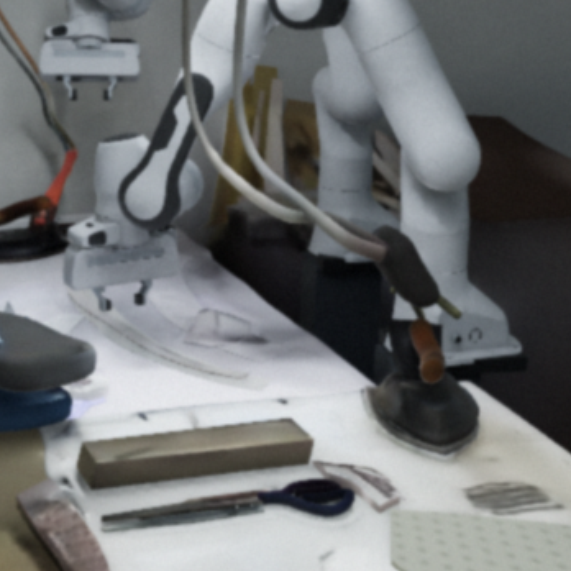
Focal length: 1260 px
Along the camera's viewing axis, the scissors located at (309, 493) are 1.46 m out.
For point (235, 268) versus the long curved strip located at (260, 381), the deeper object is point (235, 268).
The camera depth at the rectangular block located at (220, 450) is 1.50 m.
From where the picture was taken, the steam iron located at (407, 407) is about 1.63 m away.
The vector from the steam iron located at (407, 407) to the long curved strip located at (260, 381) has a length of 0.38 m.
The estimated distance from the rectangular block located at (220, 450) to point (427, 388) is 0.32 m.
The distance from the scissors located at (309, 493) to point (438, 424) is 0.22 m.
